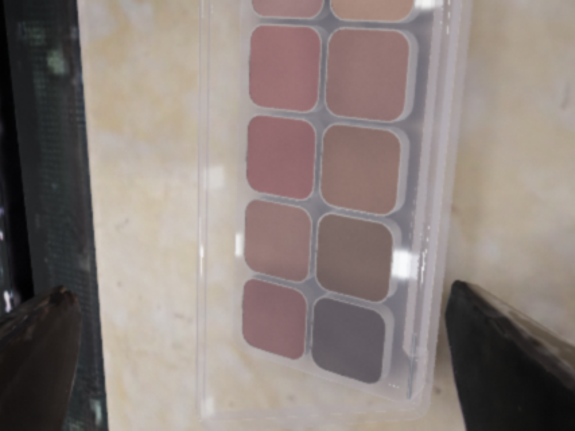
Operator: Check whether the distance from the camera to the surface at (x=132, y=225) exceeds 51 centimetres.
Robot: no
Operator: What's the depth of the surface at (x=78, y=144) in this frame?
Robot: Somewhere near 21.6 centimetres.
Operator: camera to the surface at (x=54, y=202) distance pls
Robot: Looks like 22.6 centimetres.
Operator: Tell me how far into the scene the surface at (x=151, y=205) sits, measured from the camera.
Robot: I'd say 20.4 centimetres.
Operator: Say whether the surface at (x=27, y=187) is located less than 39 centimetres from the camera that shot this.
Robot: yes
